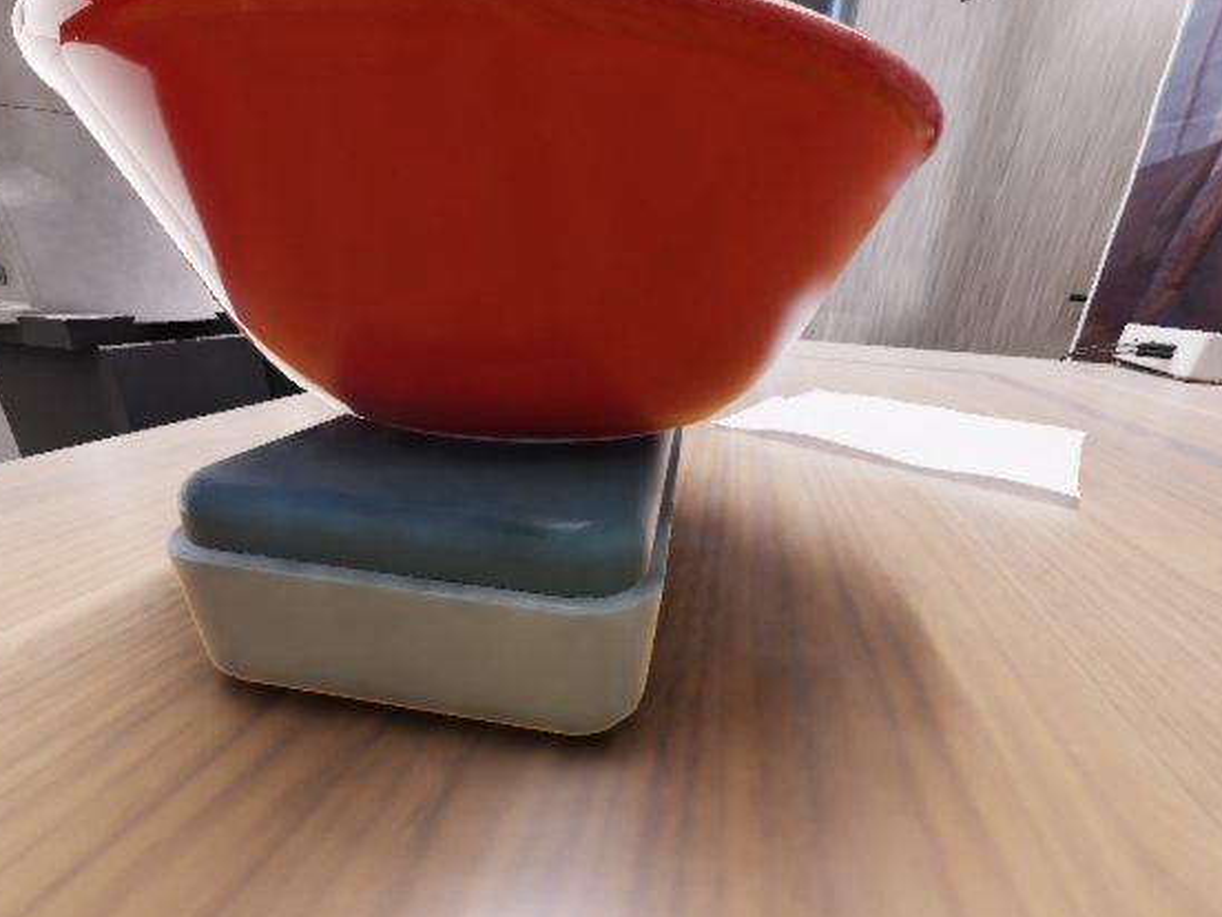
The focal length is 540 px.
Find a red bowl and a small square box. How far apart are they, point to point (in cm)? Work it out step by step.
Red bowl: pixel (428, 153), depth ≈ 6.1 cm
Small square box: pixel (388, 614), depth ≈ 7.8 cm
Difference across the image ≈ 5.6 cm
Depth difference = 7.8 − 6.1 = 1.7 cm
Distance = √(difference across the image² + depth difference²) = √(5.6² + 1.7²) = 5.9 cm
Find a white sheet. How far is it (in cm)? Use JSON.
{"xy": [895, 426], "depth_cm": 29.3}
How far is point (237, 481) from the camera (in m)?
0.081
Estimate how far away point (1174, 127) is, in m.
0.708
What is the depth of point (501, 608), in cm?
7.4
